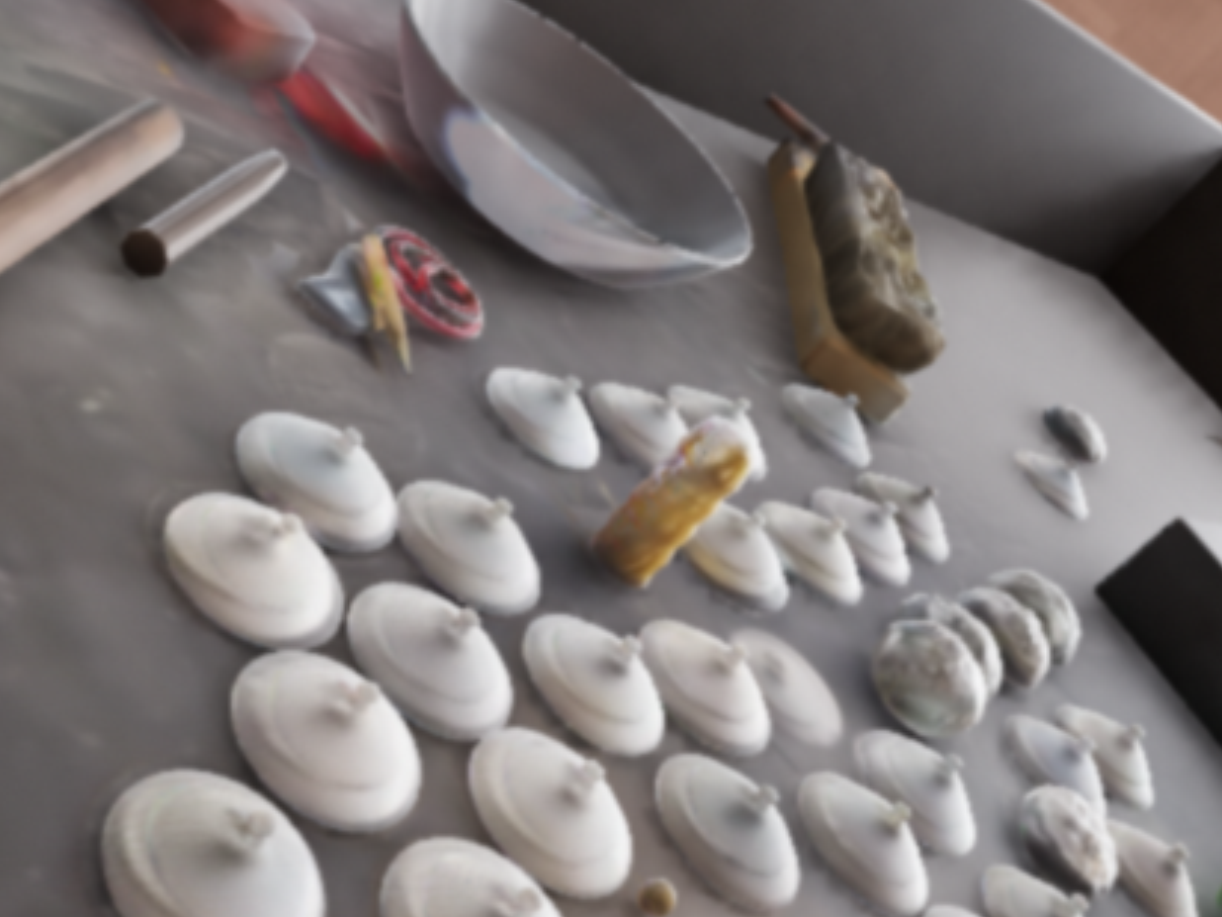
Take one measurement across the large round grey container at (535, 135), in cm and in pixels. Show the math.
True span ≈ 9.6 cm
Opposite edges: (400, 22), (713, 272)
Apparent span = √((713 - 400)² + (272 - 22)²) = 401 px
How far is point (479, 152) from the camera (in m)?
0.359
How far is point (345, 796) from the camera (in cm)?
20.5
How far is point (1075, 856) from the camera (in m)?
0.315
